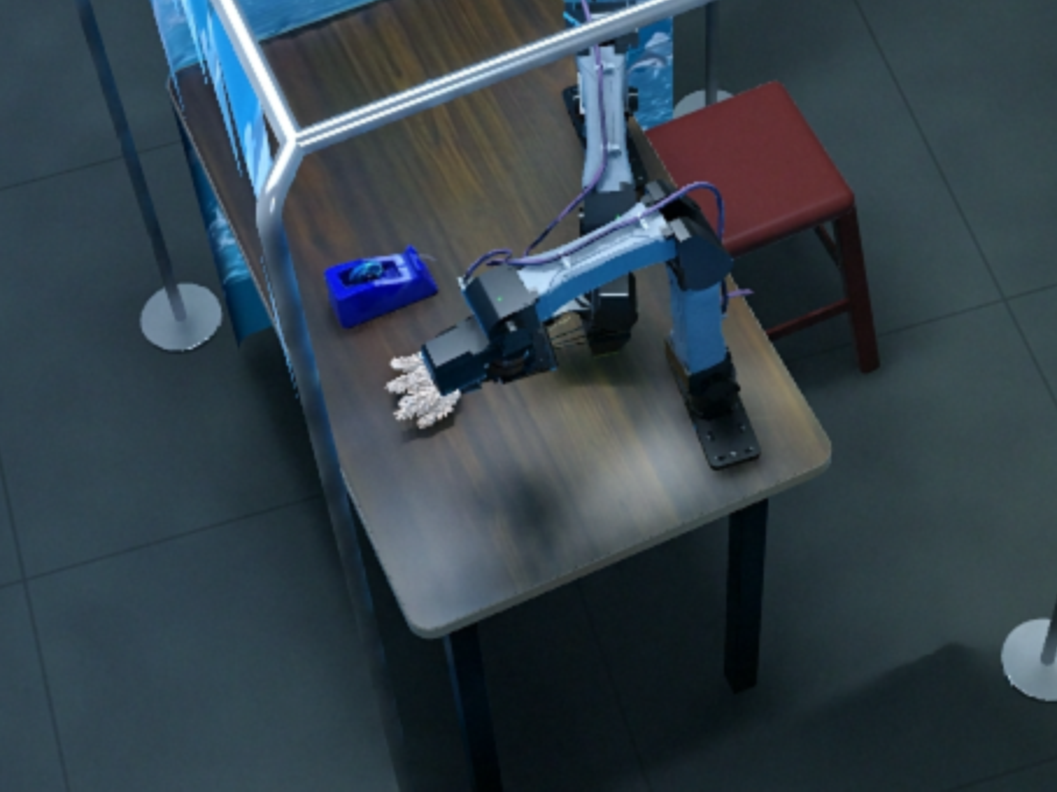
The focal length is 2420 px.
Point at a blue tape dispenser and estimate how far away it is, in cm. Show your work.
Pixel: (392, 294)
Edges: (330, 301), (425, 265)
Apparent size = √((425 − 330)² + (301 − 265)²) = 102 px
True size ≈ 13.7 cm
Distance from the camera = focal length × true size ÷ apparent size = 2420 × 13.7 ÷ 102 = 325.0 cm
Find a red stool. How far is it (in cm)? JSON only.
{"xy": [781, 189], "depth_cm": 372.5}
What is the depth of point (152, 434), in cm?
408.8
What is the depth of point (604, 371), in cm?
323.3
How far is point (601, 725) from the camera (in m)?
3.757
